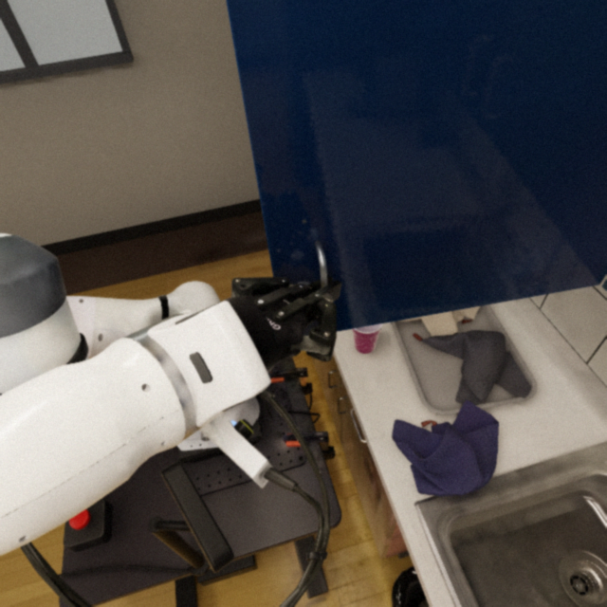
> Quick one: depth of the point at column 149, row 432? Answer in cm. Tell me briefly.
Around 27.3 centimetres.
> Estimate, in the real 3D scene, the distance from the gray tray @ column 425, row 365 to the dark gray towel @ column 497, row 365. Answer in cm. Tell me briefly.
18.1 centimetres
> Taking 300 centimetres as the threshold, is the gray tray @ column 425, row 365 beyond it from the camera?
No.
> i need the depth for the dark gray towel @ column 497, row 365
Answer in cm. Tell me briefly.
111.2 centimetres from the camera.
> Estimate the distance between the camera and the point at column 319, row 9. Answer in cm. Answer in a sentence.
I'd estimate 29.3 centimetres.
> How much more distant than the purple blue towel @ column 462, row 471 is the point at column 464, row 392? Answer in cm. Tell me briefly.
Estimated 16.2 centimetres.
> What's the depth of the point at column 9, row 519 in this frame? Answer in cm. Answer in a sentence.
It's roughly 21.9 centimetres from the lens.
